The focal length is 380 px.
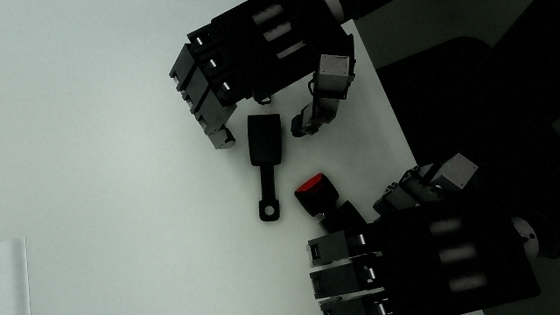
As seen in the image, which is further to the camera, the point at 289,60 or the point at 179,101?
the point at 179,101

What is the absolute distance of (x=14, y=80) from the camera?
0.63 metres

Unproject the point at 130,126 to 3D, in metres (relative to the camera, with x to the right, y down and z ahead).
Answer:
(-0.234, -0.049, 0.600)

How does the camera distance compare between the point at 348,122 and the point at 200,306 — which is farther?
the point at 348,122

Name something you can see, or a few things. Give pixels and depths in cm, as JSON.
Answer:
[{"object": "black seat belt buckle", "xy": [269, 136], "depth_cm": 56.4}]

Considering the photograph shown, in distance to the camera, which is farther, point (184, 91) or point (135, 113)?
point (135, 113)

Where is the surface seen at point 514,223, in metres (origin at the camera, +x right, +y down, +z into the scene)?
(0.223, 0.063, 0.366)

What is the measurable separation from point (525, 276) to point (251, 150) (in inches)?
14.11

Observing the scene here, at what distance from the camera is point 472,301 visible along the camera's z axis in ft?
1.12

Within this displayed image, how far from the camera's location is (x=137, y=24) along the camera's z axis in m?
0.67

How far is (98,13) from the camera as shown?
67.5cm

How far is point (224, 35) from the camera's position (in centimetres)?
42.2

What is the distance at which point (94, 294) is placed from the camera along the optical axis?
1.684 feet

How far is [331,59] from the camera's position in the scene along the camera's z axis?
401 millimetres

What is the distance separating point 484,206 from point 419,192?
0.263 ft

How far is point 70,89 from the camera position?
0.62 m

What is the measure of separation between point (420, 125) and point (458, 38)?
312mm

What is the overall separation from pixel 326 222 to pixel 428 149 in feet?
1.49
